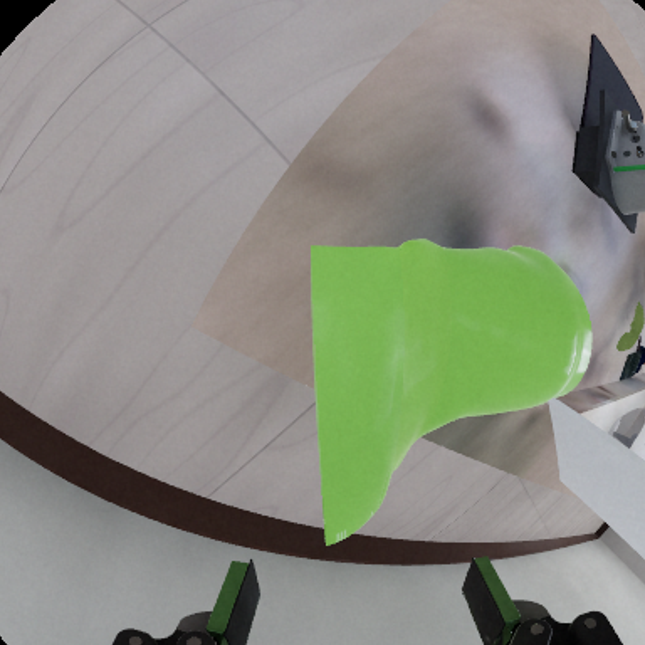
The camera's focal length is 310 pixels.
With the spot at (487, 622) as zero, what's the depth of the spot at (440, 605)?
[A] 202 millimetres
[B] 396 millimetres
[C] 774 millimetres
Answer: B
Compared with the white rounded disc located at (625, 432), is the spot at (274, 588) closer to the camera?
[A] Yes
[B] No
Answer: A
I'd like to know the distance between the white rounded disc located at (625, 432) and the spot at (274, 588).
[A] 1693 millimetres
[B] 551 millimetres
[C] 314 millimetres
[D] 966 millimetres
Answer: D
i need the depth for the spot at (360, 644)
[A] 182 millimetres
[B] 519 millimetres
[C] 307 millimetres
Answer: C
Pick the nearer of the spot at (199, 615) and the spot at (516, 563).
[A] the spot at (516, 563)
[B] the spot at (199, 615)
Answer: B
